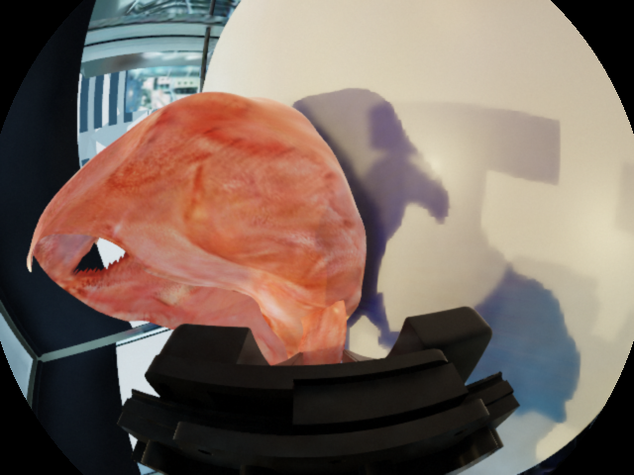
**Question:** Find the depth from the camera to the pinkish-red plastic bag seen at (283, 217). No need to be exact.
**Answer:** Roughly 4 inches.

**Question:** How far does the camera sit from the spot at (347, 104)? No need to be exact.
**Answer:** It's roughly 5 inches from the lens.

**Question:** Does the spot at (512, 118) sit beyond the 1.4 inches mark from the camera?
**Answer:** Yes

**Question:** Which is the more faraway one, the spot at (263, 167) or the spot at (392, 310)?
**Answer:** The spot at (392, 310), by depth.

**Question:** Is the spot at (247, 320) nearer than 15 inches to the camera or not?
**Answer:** Yes

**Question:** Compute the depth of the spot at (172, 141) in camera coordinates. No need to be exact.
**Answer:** I'd say 3 inches.

